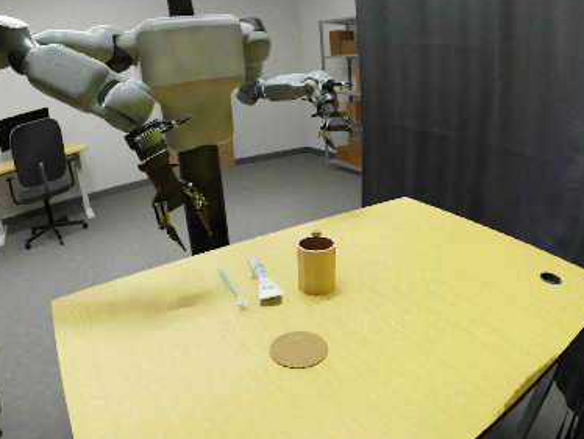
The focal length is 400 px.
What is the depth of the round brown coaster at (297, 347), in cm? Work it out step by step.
Real size ≈ 9.9 cm
Edges: (270, 349), (327, 349)
Size in pixels = 327 − 270 = 57 px
Distance = focal length × real size / size in pixels = 400 × 9.9 / 57 = 69.5 cm
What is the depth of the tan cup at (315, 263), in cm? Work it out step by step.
Real size ≈ 7.9 cm
Edges: (297, 263), (335, 263)
Size in pixels = 335 − 297 = 38 px
Distance = focal length × real size / size in pixels = 400 × 7.9 / 38 = 83.2 cm
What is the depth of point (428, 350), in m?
0.650
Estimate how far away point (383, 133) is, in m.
2.070
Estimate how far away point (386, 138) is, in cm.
207.0
